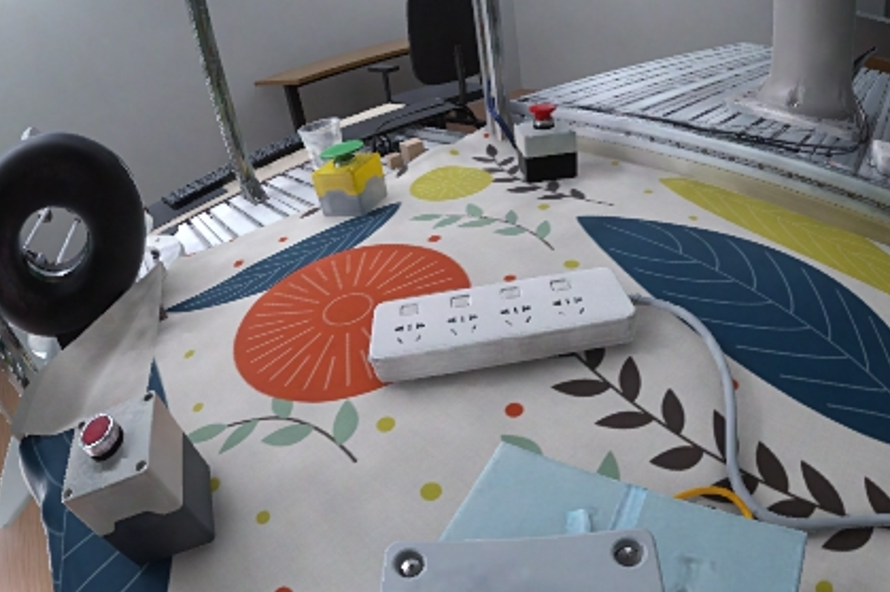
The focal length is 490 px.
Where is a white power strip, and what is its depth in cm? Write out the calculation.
Pixel: (425, 344)
Edge pixels: (369, 345), (639, 300)
Span in pixels = √((639 - 369)² + (345 - 300)²) = 274 px
Actual span ≈ 21.8 cm
Depth = focal length · actual span / span in pixels = 490 · 21.8 / 274 = 39.0 cm
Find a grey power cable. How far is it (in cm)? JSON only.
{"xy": [725, 372], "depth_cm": 31.2}
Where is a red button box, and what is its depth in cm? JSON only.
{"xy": [557, 145], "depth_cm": 61.9}
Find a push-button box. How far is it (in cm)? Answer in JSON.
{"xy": [360, 187], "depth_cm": 60.2}
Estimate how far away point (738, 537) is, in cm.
17.1
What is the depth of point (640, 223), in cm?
53.3
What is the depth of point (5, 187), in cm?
31.8
